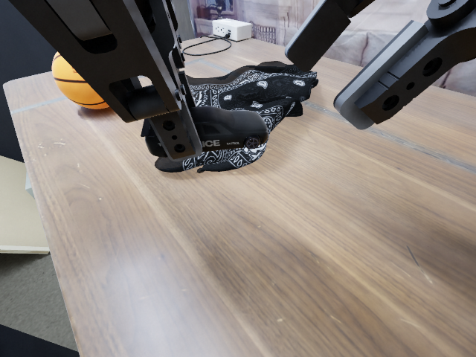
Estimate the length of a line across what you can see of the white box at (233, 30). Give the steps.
Real size ≈ 15.2 cm
Opposite edges: (212, 26), (251, 34)
Size in pixels = √((251 - 212)² + (34 - 26)²) = 40 px
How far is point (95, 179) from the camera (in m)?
0.321
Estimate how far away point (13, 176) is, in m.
1.442
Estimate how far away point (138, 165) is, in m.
0.340
